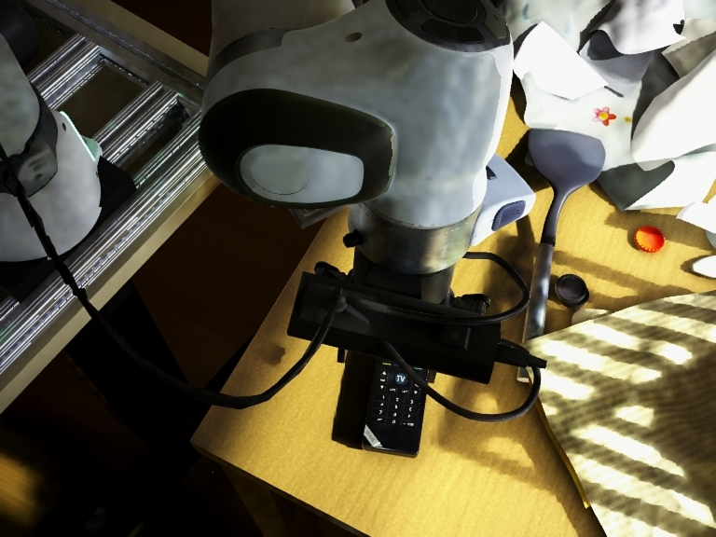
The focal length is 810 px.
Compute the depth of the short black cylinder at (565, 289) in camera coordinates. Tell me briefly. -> It's about 0.847 metres away.
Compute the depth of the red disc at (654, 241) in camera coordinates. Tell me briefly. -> It's about 0.882 metres away.
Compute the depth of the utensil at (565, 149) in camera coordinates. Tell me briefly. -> It's about 0.928 metres away.
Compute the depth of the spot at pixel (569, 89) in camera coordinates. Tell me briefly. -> It's about 0.977 metres away.
